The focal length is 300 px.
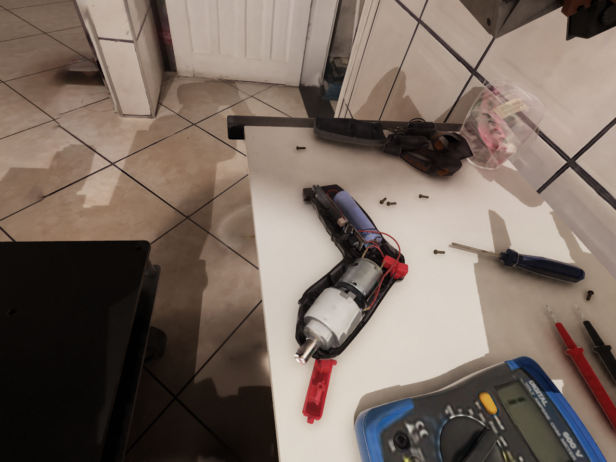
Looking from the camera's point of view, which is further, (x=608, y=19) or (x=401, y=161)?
(x=401, y=161)

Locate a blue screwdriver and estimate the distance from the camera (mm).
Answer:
[551, 269], 296 mm

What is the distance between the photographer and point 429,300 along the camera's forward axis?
27.1cm

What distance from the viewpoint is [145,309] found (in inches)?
22.89

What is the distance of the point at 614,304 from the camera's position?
30.1 centimetres

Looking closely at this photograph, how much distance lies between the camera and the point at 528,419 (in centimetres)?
18.9

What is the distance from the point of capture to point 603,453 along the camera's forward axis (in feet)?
0.702

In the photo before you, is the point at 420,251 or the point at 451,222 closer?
the point at 420,251

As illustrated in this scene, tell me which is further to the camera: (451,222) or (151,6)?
(151,6)

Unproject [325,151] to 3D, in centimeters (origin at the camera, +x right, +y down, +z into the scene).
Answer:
(2.2, -10.4, 38.6)

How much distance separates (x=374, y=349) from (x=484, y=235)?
19.8 centimetres

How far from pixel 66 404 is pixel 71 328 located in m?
0.109

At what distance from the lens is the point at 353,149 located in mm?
397

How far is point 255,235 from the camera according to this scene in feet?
0.956

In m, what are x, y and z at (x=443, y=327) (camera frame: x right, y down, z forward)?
(0.118, 0.083, 0.256)

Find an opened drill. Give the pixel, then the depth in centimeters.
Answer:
(343,301), 21.4 centimeters

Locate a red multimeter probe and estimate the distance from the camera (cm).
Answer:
(577, 351), 24.8 cm

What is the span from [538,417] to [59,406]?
1.766 feet

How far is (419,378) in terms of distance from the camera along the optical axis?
226mm

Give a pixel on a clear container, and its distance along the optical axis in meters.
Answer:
[494,155], 0.391 meters

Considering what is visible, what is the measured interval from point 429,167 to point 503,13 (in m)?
0.197
